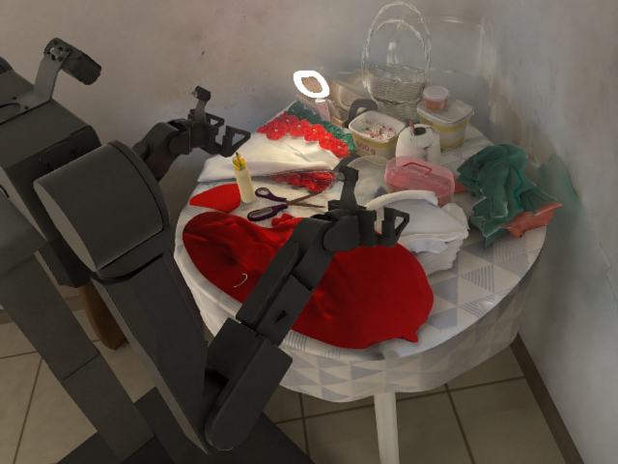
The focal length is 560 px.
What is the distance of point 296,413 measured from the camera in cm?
176.9

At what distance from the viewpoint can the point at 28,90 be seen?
2.535 feet

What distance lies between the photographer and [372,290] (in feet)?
3.579

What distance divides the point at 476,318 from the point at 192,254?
637 mm

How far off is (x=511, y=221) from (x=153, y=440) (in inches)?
33.67

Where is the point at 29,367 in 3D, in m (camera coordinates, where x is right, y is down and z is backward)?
(-1.010, 0.490, -2.033)

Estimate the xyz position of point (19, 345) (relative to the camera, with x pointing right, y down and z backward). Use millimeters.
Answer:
(-1087, 426, -2115)

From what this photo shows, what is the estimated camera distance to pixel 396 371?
107.8 cm

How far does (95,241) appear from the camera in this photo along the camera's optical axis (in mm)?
604

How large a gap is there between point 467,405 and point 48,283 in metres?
1.329

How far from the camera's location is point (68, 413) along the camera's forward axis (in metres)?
1.874

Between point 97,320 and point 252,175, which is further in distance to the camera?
point 97,320

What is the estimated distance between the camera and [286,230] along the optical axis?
1.308 meters

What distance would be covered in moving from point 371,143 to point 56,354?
85.4 cm

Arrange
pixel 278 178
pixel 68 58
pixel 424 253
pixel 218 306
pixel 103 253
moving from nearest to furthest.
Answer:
pixel 103 253 → pixel 68 58 → pixel 424 253 → pixel 218 306 → pixel 278 178

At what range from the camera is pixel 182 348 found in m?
0.737

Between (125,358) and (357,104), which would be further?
(125,358)
